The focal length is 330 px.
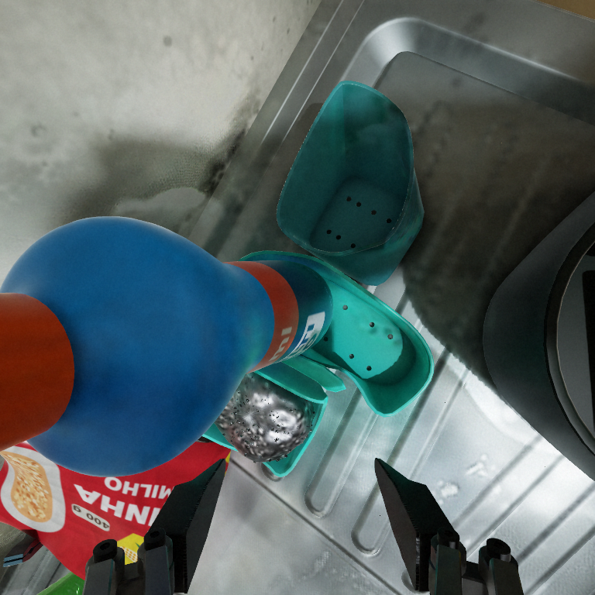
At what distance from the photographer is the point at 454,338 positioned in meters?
0.26

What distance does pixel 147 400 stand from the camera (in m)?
0.07

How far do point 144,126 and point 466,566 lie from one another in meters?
0.25

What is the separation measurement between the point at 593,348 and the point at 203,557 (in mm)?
372

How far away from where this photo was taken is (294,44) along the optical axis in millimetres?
270

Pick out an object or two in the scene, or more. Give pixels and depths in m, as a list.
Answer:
- teal sink caddy [346, 154]: 0.257 m
- blue cleaner bottle [162, 362]: 0.070 m

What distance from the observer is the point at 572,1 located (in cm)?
86.0

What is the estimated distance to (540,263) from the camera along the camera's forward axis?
188 mm

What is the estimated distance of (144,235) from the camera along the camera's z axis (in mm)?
76

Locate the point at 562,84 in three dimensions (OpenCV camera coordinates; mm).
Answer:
(192, -154, 241)

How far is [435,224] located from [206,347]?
24.7 centimetres

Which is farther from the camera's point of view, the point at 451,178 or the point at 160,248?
the point at 451,178

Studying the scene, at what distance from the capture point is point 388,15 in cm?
26.8

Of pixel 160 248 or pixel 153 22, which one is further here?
pixel 153 22

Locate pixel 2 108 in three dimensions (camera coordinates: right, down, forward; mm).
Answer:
(-125, -80, 141)

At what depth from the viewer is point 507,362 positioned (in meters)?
0.20

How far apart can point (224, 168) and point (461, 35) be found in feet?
0.69

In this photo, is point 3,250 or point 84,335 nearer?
point 84,335
